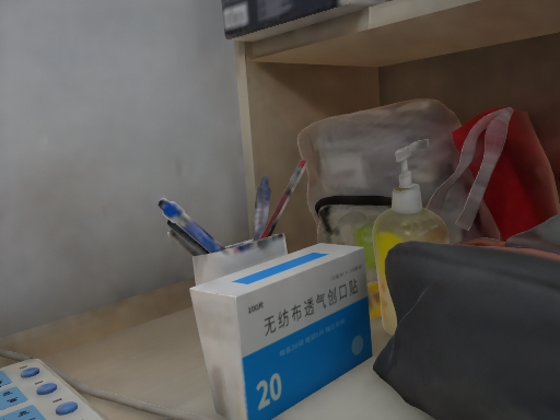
Looking through the camera, the red writing utensil located at (267, 231) is about 19.0 in away.
For the point at (534, 252) versus the off-white power cord located at (69, 378), the deeper object is the off-white power cord located at (69, 378).
The distance from the camera to the black pen located at (187, 236) is 16.5 in.
Of the point at (387, 244) and the point at (482, 224), the more remote from the camera is the point at (482, 224).
